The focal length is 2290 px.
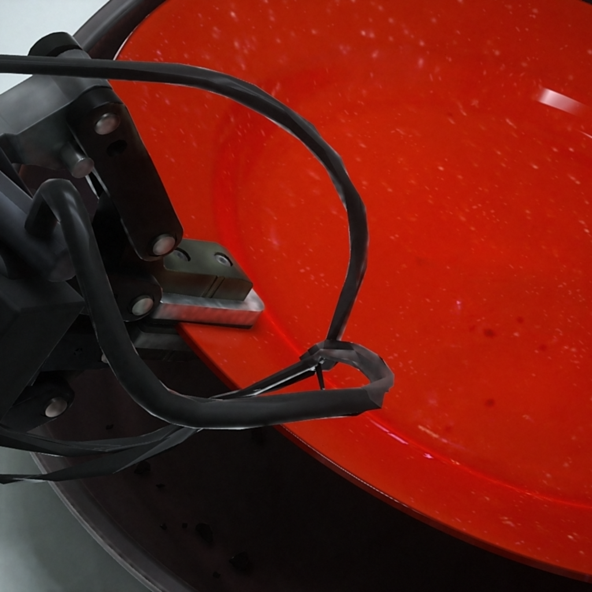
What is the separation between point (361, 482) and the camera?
1.754 ft

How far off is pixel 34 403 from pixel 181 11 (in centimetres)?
15.9

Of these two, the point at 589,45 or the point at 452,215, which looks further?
the point at 589,45

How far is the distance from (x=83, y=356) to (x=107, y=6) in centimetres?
18.9

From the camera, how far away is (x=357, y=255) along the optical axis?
1.480 feet

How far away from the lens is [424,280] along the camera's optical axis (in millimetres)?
634

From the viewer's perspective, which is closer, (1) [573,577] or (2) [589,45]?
(1) [573,577]

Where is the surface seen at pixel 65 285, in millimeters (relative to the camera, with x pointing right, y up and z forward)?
(-39, 2, 386)

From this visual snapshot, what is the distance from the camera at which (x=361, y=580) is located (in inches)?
24.99

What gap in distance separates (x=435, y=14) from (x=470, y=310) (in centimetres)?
12.3

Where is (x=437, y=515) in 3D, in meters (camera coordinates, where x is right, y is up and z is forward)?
(0.033, -0.051, 0.535)

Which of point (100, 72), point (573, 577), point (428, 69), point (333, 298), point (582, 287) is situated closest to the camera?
point (100, 72)

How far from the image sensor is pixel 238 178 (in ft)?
2.088

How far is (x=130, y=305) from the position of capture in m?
0.537

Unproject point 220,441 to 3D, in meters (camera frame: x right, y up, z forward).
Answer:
(-0.022, -0.042, 0.664)

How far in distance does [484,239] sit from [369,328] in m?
0.063

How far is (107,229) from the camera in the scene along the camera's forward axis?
533 mm

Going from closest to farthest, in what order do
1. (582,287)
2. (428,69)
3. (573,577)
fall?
(573,577) → (582,287) → (428,69)

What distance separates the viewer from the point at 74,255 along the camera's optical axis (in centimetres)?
35.9

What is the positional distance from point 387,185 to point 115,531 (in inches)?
5.58

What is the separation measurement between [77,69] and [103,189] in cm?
10.5

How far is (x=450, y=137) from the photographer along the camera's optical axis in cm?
69.0

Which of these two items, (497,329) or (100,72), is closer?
(100,72)
